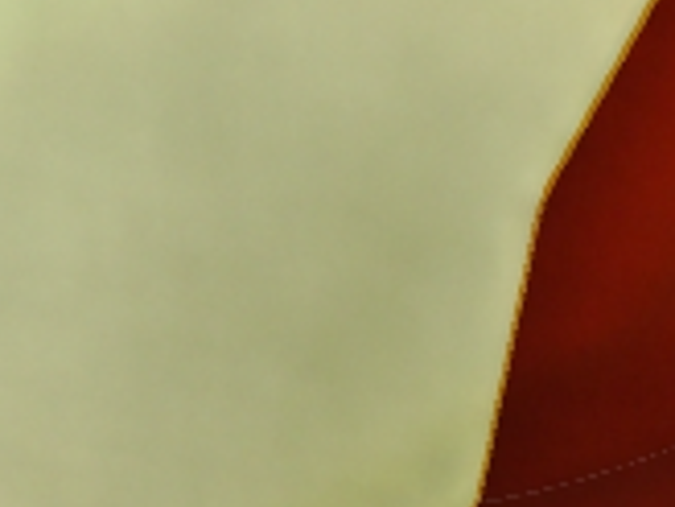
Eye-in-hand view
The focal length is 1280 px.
Give the depth of the point at (644, 389) relative to the camera.
(A) 82 millimeters (B) 120 millimeters
Answer: (B) 120 millimeters
Checking: how far is the point at (524, 129) from my camera right now?
(A) 45 millimeters (B) 189 millimeters (C) 389 millimeters (D) 92 millimeters
Answer: (D) 92 millimeters
How far would I have to move to get from the point at (602, 241) to the point at (335, 381) in a straight line?
(A) 37 millimeters (B) 126 millimeters (C) 84 millimeters (D) 56 millimeters
Answer: (A) 37 millimeters
Depth reading at the point at (602, 241)?
(A) 167 millimeters (B) 236 millimeters (C) 119 millimeters
Answer: (C) 119 millimeters
